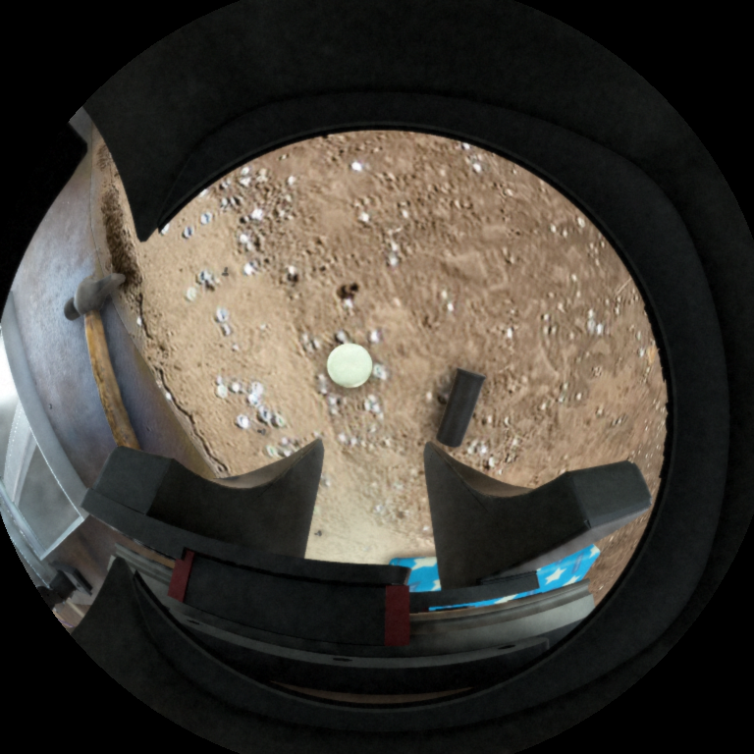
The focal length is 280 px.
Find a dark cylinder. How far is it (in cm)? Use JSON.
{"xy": [461, 403], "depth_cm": 20.5}
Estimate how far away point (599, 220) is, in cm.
1.0
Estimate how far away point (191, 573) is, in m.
0.024
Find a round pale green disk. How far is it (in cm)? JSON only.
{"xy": [343, 367], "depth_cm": 21.3}
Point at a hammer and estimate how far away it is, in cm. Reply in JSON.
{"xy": [89, 301], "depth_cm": 15.1}
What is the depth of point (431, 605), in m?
0.057
